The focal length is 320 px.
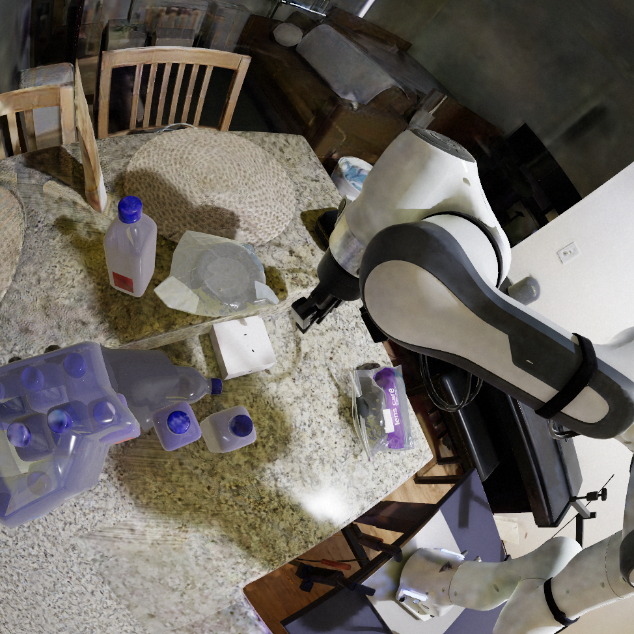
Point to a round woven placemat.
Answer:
[166,172]

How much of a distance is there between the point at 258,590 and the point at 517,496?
5.206ft

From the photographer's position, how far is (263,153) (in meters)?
0.711

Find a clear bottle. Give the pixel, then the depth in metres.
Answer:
(193, 379), 0.496 metres

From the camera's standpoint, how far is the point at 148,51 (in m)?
0.591

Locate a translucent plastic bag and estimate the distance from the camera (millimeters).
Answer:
(229, 274), 511 millimeters

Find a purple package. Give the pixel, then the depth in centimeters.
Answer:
(392, 433), 63.0 centimeters

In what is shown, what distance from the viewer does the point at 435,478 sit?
1.508m

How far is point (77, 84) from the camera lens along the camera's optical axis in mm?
290

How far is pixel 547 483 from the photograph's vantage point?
3.645 feet

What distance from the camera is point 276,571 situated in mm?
1127

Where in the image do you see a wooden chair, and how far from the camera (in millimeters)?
(213, 55), 714 millimeters

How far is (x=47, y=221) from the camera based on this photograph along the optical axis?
1.337 feet

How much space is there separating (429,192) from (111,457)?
1.933 feet

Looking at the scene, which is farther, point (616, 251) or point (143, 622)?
point (616, 251)

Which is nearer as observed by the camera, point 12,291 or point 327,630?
point 12,291

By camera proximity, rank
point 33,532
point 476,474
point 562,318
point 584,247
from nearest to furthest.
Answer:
point 33,532 < point 476,474 < point 584,247 < point 562,318

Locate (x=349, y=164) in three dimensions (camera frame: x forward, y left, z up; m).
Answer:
(2.043, -0.230, 1.062)

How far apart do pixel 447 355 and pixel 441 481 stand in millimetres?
1621

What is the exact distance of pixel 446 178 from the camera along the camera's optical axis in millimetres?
245

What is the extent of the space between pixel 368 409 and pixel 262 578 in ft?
3.743

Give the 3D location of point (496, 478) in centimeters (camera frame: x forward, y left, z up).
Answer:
(170.6, -119.9, -106.6)
